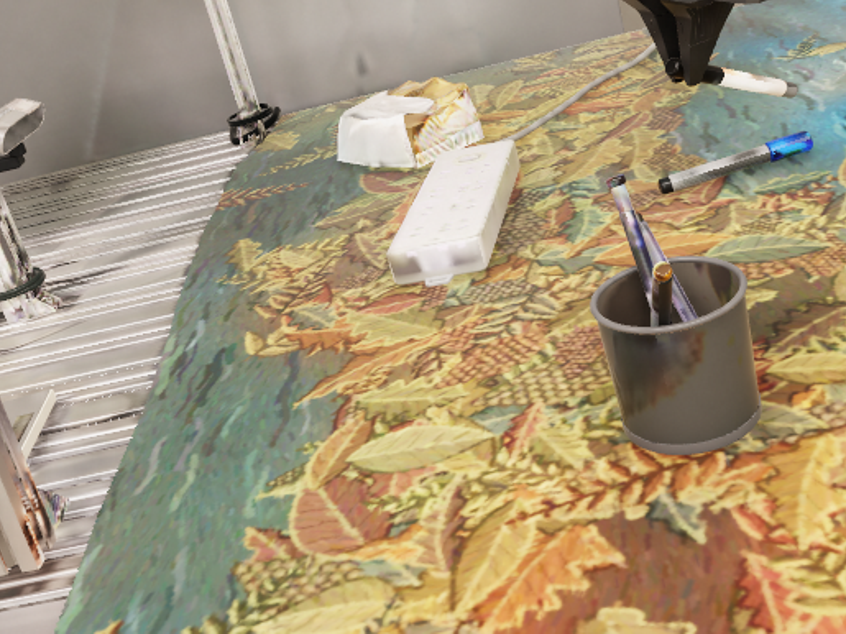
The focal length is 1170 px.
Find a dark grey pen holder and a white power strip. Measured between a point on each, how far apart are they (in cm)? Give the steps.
Dark grey pen holder: at (680, 404), depth ≈ 61.8 cm
White power strip: at (475, 209), depth ≈ 96.6 cm
Difference across the image ≈ 15.0 cm
Depth difference = 96.6 − 61.8 = 34.8 cm
Total distance = √(difference across the image² + depth difference²) = √(15.0² + 34.8²) = 37.9 cm
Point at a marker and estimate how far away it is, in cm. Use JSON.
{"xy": [753, 82], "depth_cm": 85.2}
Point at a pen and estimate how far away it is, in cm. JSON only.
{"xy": [643, 260], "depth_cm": 66.2}
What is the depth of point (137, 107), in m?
1.55
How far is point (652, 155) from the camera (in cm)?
106.1
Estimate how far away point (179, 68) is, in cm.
153.1
